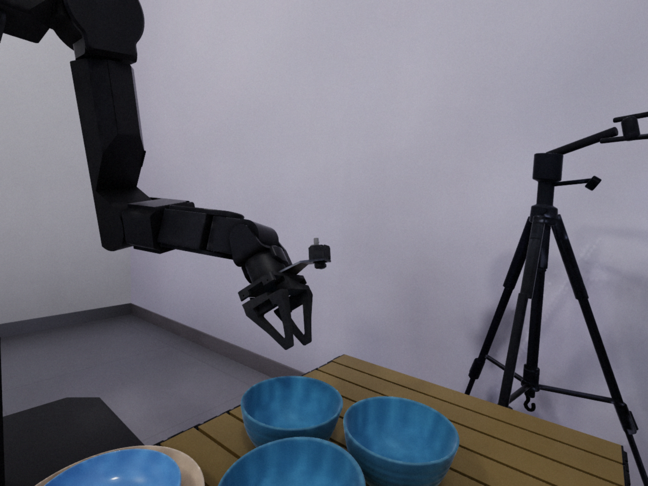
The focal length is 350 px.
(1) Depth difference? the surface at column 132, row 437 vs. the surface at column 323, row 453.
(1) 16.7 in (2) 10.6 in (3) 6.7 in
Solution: (1)
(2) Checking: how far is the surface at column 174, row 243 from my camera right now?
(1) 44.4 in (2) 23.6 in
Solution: (2)
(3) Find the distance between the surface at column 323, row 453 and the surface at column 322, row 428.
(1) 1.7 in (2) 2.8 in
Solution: (1)
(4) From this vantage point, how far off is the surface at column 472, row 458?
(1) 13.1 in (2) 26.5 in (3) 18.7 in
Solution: (3)
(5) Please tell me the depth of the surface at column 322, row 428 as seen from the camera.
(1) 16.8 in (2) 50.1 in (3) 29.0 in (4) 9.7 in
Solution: (1)
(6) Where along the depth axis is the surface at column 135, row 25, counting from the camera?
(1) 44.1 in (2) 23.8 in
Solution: (2)
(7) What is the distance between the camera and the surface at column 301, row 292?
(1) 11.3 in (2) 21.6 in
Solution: (2)
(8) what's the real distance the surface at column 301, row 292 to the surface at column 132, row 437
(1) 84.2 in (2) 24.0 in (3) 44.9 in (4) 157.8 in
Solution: (2)
